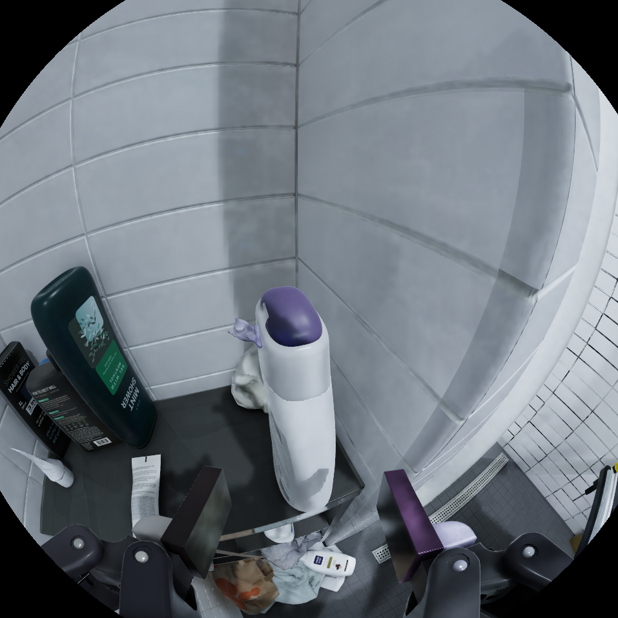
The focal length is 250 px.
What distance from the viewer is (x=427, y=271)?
109 mm

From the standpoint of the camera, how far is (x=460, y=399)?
0.100 metres

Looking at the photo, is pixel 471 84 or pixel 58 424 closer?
pixel 471 84

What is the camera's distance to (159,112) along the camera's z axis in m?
0.149

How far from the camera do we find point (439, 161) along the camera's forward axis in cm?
8.4

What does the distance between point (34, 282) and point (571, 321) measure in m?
0.664

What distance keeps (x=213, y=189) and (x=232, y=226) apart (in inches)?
1.75

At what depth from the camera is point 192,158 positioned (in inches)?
7.38

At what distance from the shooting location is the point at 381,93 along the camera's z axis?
0.317 ft

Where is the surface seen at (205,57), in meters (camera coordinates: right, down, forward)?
(-0.098, -0.235, 0.133)

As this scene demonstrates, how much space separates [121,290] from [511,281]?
0.318 m

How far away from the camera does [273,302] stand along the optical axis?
0.359 ft

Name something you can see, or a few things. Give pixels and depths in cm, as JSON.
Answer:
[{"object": "tube", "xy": [148, 480], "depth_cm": 19.2}, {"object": "tall dark green bottle", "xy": [87, 339], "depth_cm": 16.5}, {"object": "tall white bottle", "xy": [309, 436], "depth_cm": 10.7}]

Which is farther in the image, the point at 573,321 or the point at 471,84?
the point at 573,321

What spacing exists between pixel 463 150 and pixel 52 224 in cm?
33.6

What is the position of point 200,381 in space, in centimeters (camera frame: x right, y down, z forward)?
(-15.6, 10.4, 32.5)

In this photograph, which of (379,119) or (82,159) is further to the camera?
(82,159)

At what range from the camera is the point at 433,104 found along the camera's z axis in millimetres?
73
